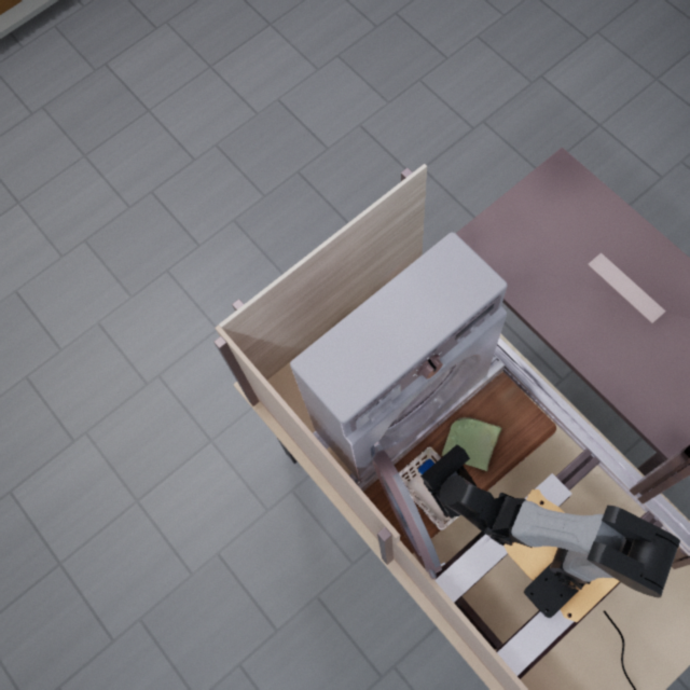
Question: Which is the far one, point 485,484 or point 455,254?
Answer: point 485,484

Question: Work out whether the washing machine soap drawer at 388,401 or point 329,638 is the more distant one.
Answer: point 329,638

Question: I'd like the distance from the camera to the washing machine door at 396,493.
Answer: approx. 4.8 feet

Question: Straight-line distance, point 28,619 to point 455,254?
Answer: approx. 6.3 feet

Question: how far away is point 549,325 from the camera in this shot
Answer: approx. 6.7 feet

Question: is point 583,280 nearer to camera compared to point 231,257
Answer: yes

Question: How far away from the viewer does point 28,619 sit?
Answer: approx. 8.5 feet

